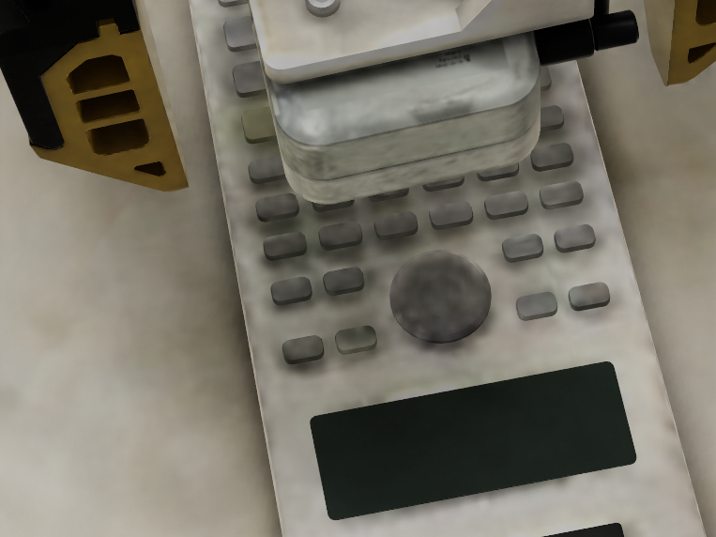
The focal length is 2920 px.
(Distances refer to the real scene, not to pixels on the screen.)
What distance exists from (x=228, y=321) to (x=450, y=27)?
155 mm

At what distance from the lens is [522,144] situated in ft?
1.51

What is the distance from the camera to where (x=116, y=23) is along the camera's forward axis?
50.9 cm

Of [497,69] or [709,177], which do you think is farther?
[709,177]

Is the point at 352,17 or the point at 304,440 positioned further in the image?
the point at 304,440

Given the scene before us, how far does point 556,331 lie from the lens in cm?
56.9

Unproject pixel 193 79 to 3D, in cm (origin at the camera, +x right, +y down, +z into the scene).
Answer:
(-3.4, -4.0, 61.2)

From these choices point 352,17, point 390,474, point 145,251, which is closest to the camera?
point 352,17

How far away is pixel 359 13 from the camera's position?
1.465ft

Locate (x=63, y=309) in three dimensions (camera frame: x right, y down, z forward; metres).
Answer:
(-0.059, 0.008, 0.589)

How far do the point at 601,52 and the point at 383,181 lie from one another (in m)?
0.16

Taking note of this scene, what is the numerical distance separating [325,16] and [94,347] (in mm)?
157

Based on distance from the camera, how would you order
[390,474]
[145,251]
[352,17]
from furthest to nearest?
[145,251], [390,474], [352,17]

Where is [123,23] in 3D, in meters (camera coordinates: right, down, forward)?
(-0.041, -0.043, 0.508)

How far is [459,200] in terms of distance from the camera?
22.95 inches

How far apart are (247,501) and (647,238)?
0.10 meters

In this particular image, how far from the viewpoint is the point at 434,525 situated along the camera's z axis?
0.55 metres

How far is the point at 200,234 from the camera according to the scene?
0.60 metres

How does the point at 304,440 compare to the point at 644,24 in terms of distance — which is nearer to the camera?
the point at 304,440

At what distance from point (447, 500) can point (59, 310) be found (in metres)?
0.09

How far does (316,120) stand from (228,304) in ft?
0.48

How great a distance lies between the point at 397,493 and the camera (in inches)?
21.86

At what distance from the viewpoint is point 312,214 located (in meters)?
0.58
